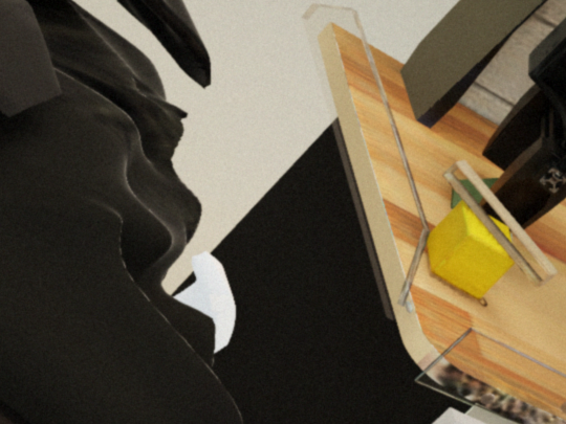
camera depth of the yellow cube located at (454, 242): 38.1 inches
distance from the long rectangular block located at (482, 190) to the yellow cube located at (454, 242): 1.1 inches
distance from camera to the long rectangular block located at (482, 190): 38.4 inches
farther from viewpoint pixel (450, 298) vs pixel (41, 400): pixel (450, 298)
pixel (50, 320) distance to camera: 31.2 inches
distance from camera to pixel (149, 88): 36.3 inches
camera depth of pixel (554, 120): 40.7 inches
